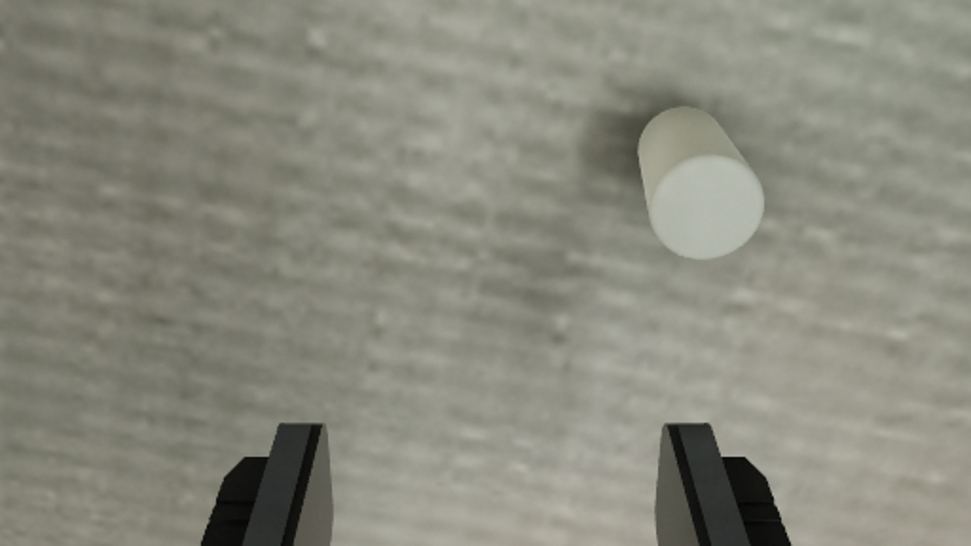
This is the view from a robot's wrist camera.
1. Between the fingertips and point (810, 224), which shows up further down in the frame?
The fingertips.
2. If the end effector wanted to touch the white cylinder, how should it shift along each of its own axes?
31mm right, 35mm up, 32mm forward.
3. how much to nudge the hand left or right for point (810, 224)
63mm right.
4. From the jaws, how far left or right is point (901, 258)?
82mm right.
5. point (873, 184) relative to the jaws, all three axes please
74mm right, 24mm up, 62mm forward.
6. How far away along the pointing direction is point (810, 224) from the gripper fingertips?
62mm.
